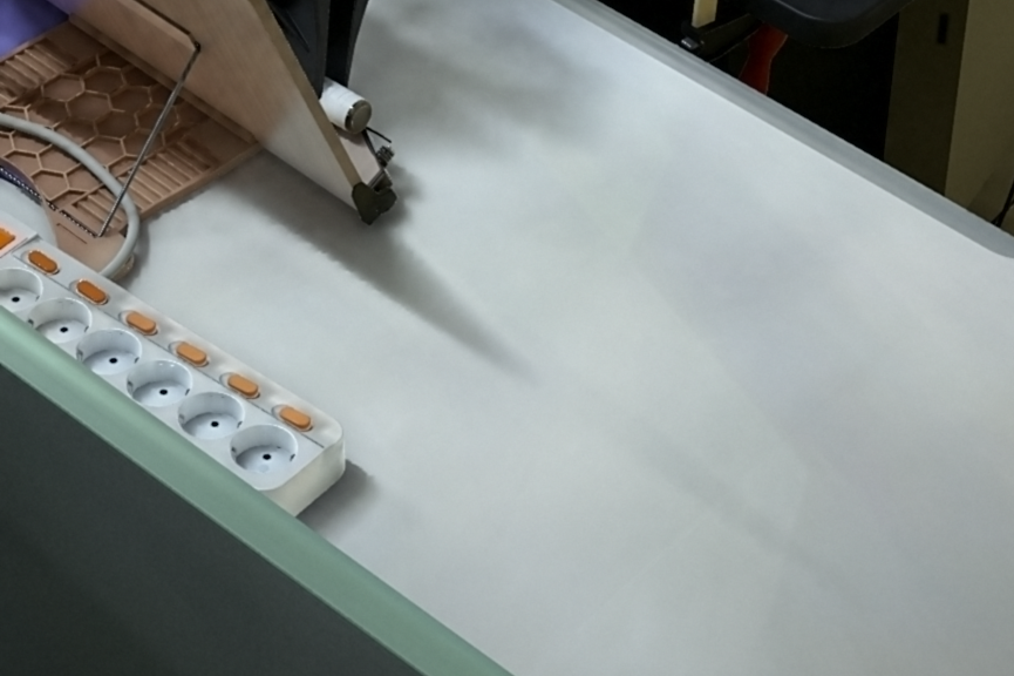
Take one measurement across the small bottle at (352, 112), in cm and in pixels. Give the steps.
Physical span: about 3.5 cm
Edge pixels: (322, 95), (369, 122)
Apparent span = sqrt((369 - 322)^2 + (122 - 95)^2) = 54 px
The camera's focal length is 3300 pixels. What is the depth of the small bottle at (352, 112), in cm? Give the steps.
Depth = focal length * physical span / apparent span = 3300 * 3.5 / 54 = 213.9 cm
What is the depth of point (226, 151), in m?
2.202
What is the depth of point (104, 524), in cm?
148.3
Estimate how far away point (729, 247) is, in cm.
215.7
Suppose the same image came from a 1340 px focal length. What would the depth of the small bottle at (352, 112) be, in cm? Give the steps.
Depth = focal length * physical span / apparent span = 1340 * 3.5 / 54 = 86.9 cm
